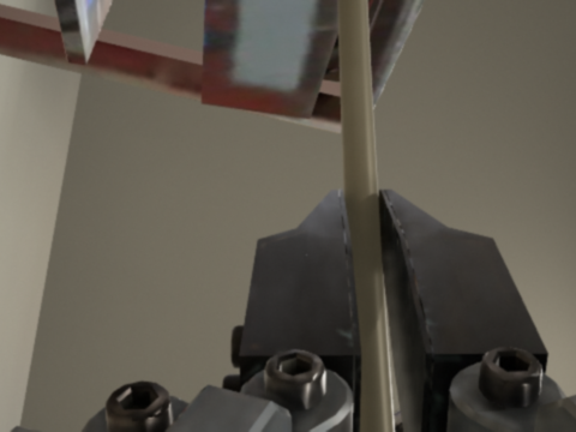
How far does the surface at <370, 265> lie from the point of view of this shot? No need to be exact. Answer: 12 cm
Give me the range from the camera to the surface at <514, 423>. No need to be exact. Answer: 6 cm
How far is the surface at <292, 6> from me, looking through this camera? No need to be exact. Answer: 69 cm
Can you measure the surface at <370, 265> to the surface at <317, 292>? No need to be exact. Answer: 4 cm
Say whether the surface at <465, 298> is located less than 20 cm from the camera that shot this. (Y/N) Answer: Y
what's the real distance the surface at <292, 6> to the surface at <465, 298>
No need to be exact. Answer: 63 cm
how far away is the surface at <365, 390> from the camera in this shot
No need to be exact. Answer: 11 cm
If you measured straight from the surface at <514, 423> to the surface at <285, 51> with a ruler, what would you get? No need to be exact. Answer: 72 cm
